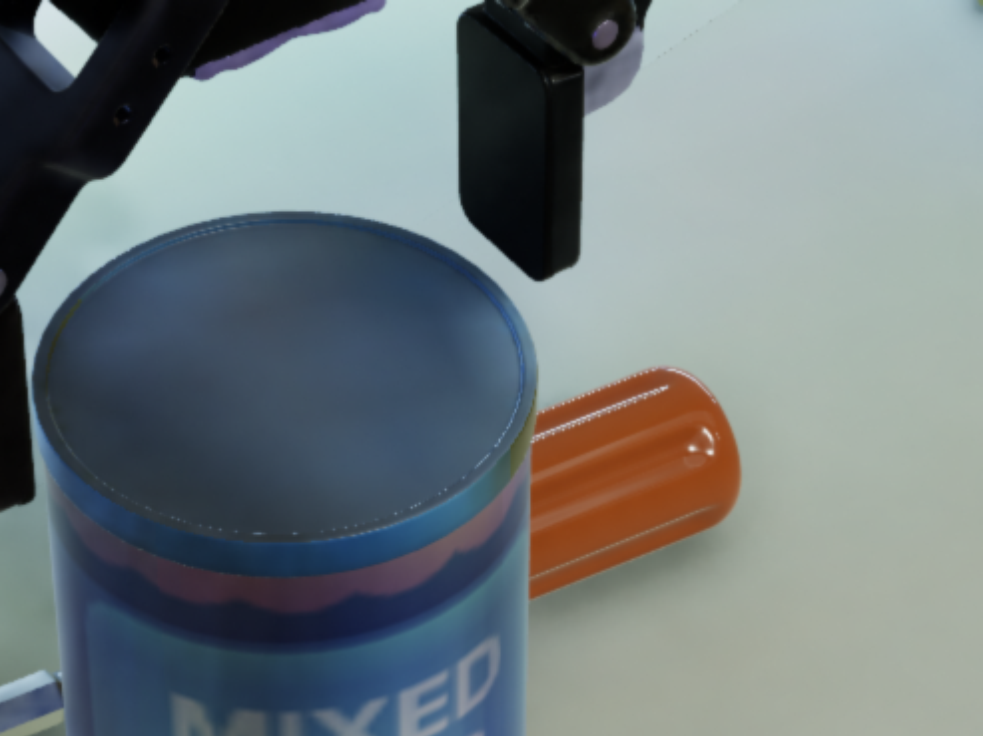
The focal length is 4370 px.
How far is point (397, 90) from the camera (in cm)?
87.1
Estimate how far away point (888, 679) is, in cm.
74.7
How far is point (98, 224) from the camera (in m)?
0.842
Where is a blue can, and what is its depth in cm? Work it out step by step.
Location: (248, 485)
Edges: (53, 584), (527, 584)
Apparent size = 527 - 53 = 474 px
Real size: about 7.0 cm
Depth = focal length * real size / apparent size = 4370 * 7.0 / 474 = 64.5 cm
